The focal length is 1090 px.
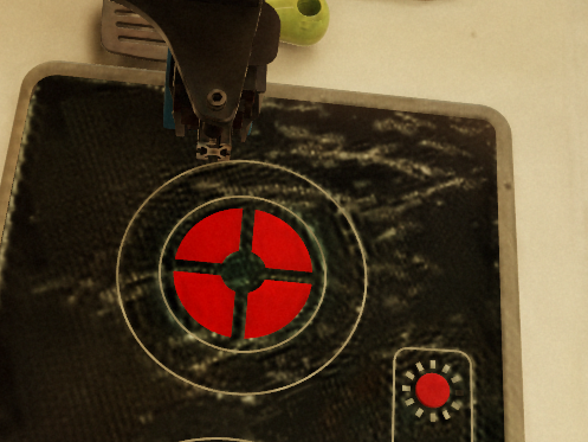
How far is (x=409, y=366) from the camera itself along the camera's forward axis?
0.393 m

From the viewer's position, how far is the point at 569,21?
1.536 ft

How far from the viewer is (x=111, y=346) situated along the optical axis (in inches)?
15.12

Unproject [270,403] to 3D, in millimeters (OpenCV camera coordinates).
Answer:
(-8, 63, 382)

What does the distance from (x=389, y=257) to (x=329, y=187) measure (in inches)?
1.40

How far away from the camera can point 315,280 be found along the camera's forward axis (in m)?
0.402

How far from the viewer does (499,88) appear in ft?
1.477

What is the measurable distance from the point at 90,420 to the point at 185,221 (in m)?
0.080

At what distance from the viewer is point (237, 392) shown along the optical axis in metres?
0.382

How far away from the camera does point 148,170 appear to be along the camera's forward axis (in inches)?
16.26

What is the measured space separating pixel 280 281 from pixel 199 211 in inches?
1.60

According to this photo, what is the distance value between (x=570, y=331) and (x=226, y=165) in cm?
14.4

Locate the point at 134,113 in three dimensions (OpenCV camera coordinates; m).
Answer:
(-0.062, -0.042, 0.422)

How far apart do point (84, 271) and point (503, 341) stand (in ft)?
0.504

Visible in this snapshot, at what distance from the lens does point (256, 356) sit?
38.8cm

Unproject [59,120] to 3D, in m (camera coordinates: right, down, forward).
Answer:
(-0.089, -0.038, 0.417)

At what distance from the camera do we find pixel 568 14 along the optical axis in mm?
470
